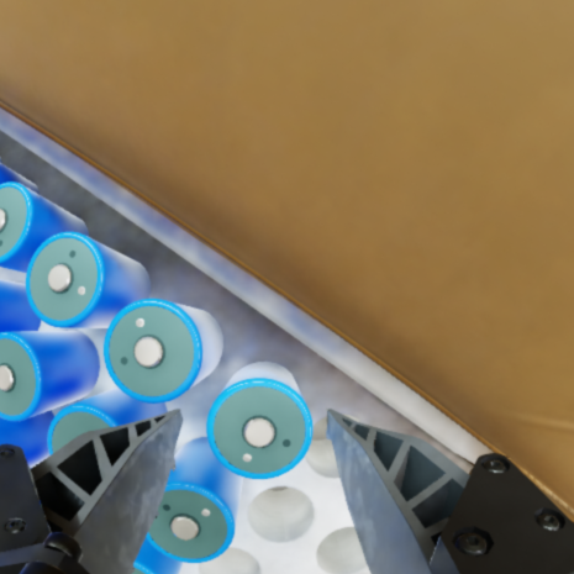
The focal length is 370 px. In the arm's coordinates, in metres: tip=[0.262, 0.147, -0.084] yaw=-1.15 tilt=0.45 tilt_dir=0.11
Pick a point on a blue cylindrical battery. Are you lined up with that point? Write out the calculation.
Blue cylindrical battery: pixel (252, 415)
Going straight down, the gripper lands at: (251, 431)
Gap right in the image: about 0.000 m
Gap up in the image: about 0.005 m
Image right, in the arm's axes = (cos(yaw), sin(yaw)) = (cos(-1.15), sin(-1.15)) = (0.408, -0.913)
Image up, in the arm's axes = (-sin(yaw), cos(yaw)) = (0.913, 0.408)
Move = gap right * image right + gap up * image up = 0.000 * (0.408, -0.913) + 0.005 * (0.913, 0.408) = (0.005, 0.002) m
Target = tip + move = (0.262, 0.147) + (0.005, 0.002) = (0.267, 0.149) m
Length of the move = sqrt(0.005^2 + 0.002^2) = 0.005 m
Lined up (within 0.02 m)? 0.005 < 0.02, so yes
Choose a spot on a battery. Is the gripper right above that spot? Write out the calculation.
Battery: pixel (12, 370)
Going straight down, the gripper lands at: (251, 431)
Gap right in the image: about -0.102 m
Gap up in the image: about 0.018 m
Image right, in the arm's axes = (cos(yaw), sin(yaw)) = (cos(-1.15), sin(-1.15)) = (0.408, -0.913)
Image up, in the arm's axes = (-sin(yaw), cos(yaw)) = (0.913, 0.408)
Move = gap right * image right + gap up * image up = -0.102 * (0.408, -0.913) + 0.018 * (0.913, 0.408) = (-0.025, 0.100) m
Target = tip + move = (0.262, 0.147) + (-0.025, 0.100) = (0.237, 0.247) m
Length of the move = sqrt((-0.025)^2 + 0.100^2) = 0.103 m
Lined up (within 0.02 m)? 0.103 >= 0.02, so no
